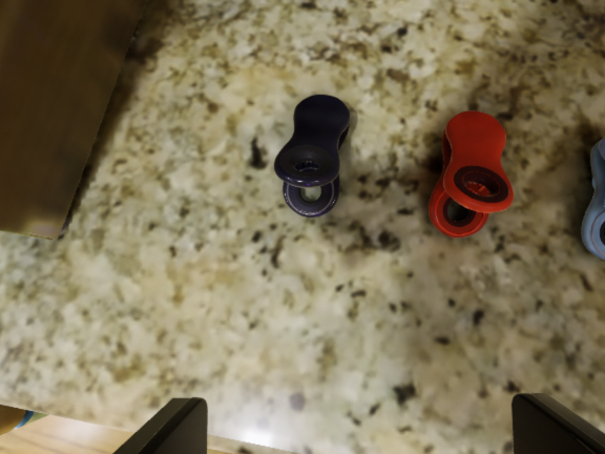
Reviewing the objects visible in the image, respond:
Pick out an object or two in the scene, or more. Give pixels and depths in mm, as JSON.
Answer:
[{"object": "red clip", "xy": [466, 151], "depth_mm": 156}, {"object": "dark clamp", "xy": [320, 120], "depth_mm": 175}]

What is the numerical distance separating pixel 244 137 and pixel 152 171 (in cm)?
6.1

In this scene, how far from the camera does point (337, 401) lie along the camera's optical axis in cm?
16.5

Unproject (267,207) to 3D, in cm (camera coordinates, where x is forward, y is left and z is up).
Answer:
(19.3, 2.0, 1.2)

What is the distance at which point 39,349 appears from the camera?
194 mm

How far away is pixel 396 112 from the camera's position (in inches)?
7.65

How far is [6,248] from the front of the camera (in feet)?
0.691

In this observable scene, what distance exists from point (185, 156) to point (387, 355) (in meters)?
0.170

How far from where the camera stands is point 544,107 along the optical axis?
0.181m

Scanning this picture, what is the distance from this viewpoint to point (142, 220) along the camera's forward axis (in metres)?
0.203

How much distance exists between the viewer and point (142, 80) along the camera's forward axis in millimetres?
224

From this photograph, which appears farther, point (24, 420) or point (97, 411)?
point (24, 420)

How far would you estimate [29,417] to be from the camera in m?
0.420

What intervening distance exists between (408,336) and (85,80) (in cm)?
24.0

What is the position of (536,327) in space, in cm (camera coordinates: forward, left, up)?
(15.7, -12.7, -5.4)

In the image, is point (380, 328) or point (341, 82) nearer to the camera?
point (380, 328)

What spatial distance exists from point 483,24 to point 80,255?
0.968 ft

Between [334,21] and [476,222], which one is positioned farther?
[334,21]
